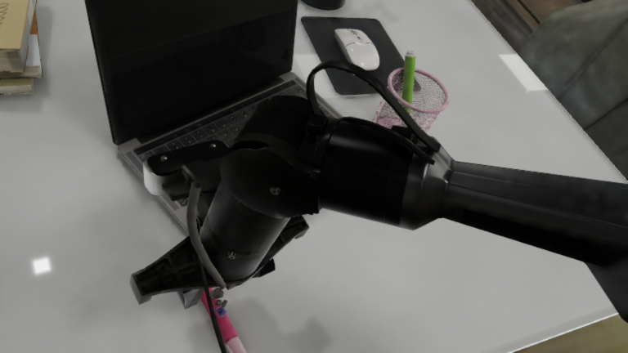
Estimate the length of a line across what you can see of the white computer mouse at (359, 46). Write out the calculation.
Real size ≈ 5.4 cm
Endpoints: (344, 55), (371, 40)
Size in the image = √((371 − 344)² + (55 − 40)²) = 31 px
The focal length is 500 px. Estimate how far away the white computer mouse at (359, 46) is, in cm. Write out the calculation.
Depth = focal length × real size ÷ size in the image = 500 × 5.4 ÷ 31 = 87.1 cm
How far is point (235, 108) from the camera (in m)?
0.69
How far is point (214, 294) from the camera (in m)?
0.36
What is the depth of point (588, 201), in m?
0.26
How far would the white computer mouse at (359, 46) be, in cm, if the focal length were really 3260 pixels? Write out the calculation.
Depth = focal length × real size ÷ size in the image = 3260 × 5.4 ÷ 31 = 567.9 cm
